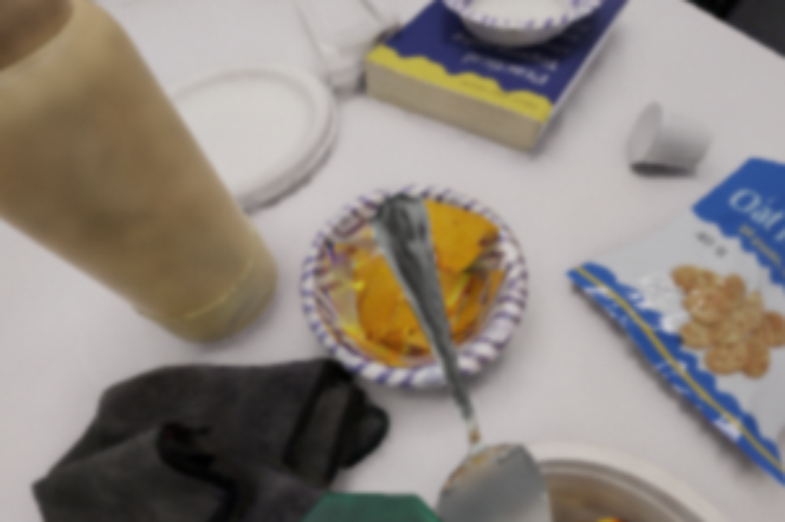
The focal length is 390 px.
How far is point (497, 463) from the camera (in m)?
0.172
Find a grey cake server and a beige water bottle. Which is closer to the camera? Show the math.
Grey cake server: pixel (489, 479), depth ≈ 17.1 cm
Beige water bottle: pixel (170, 240), depth ≈ 19.7 cm
Depths: 17.1 < 19.7
Answer: grey cake server
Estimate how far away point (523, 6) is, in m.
0.418
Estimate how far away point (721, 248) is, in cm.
25.4
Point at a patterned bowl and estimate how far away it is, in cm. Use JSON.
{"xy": [331, 331], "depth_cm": 24.5}
